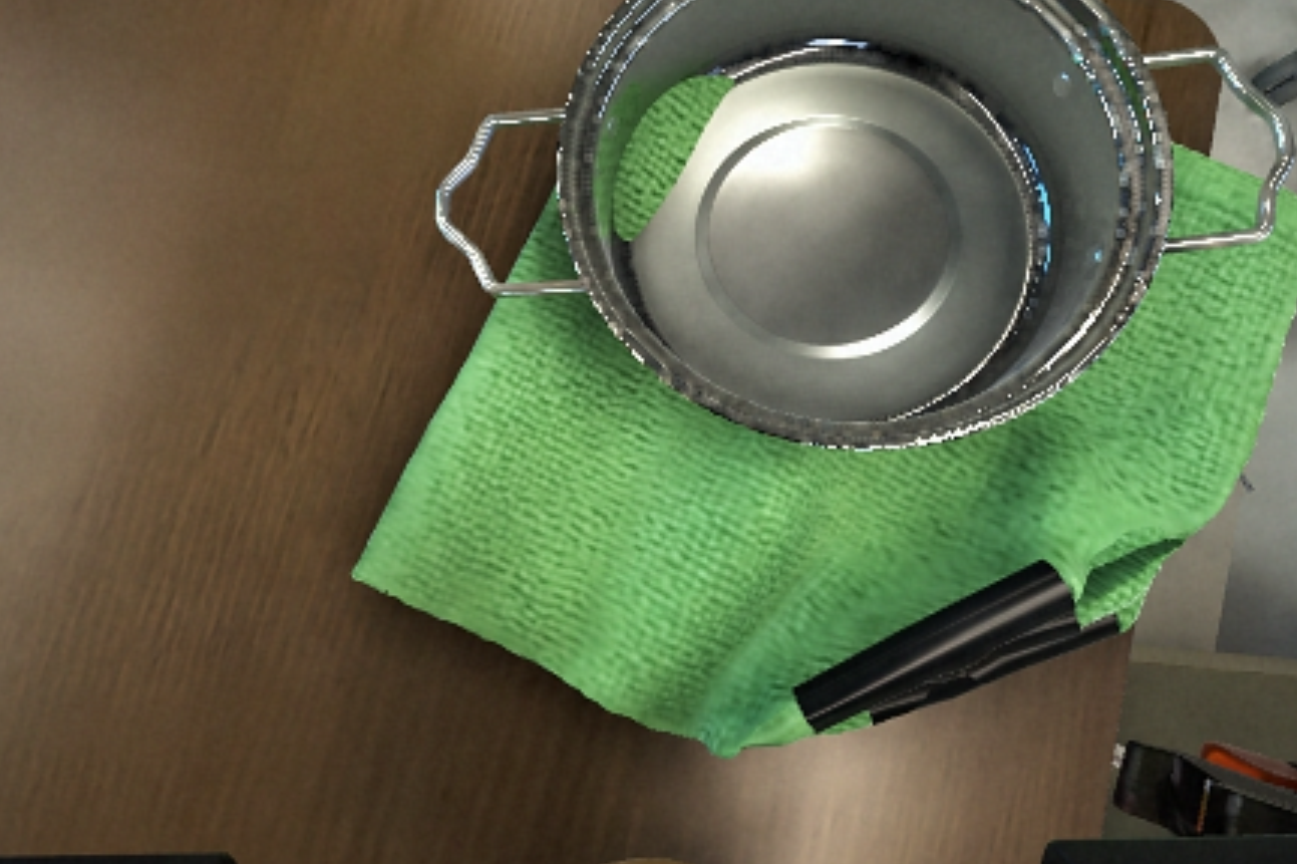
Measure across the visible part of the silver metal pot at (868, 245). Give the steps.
True span ≈ 10.1 cm
Edges: (598, 32), (1131, 317)
Apparent span = sqrt((1131 - 598)^2 + (317 - 32)^2) = 604 px
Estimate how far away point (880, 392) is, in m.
0.14
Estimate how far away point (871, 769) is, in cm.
15.6
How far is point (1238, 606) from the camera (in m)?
0.87
